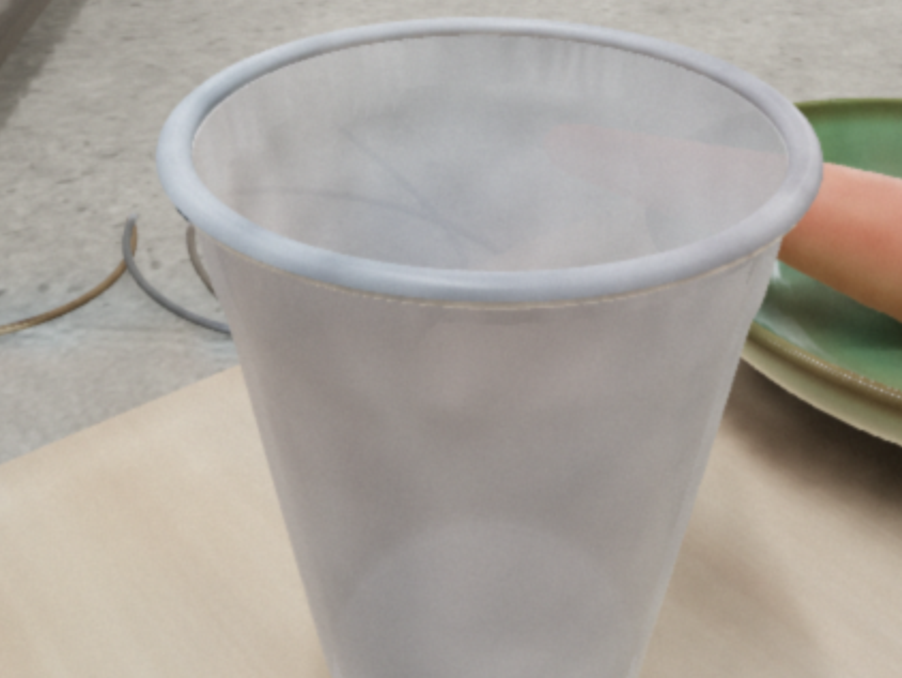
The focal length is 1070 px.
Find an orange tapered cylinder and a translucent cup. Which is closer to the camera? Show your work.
Orange tapered cylinder: at (860, 227), depth ≈ 29.4 cm
Translucent cup: at (558, 306), depth ≈ 13.2 cm
Depths: 13.2 < 29.4
Answer: translucent cup
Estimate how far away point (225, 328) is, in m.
1.10
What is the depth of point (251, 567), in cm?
24.5
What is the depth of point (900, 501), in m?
0.27
